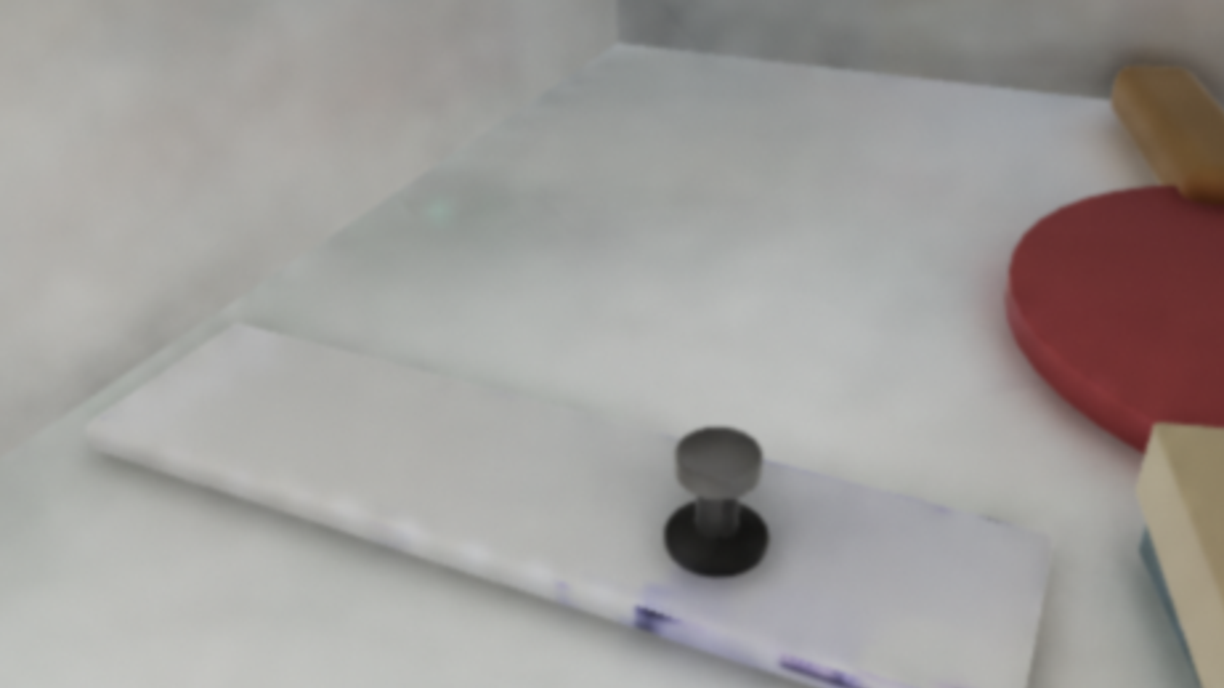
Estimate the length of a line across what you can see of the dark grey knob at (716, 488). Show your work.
Actual size ≈ 2.7 cm
Edge pixels: (716, 427), (716, 579)
Size in the image = 579 − 427 = 152 px
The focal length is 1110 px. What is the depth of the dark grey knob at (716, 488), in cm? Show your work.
Depth = focal length × actual size / size in the image = 1110 × 2.7 / 152 = 19.7 cm
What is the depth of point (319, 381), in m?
0.262
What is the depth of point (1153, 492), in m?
0.202
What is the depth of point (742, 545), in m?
0.205
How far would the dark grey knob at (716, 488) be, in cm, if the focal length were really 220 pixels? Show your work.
Depth = focal length × actual size / size in the image = 220 × 2.7 / 152 = 3.9 cm
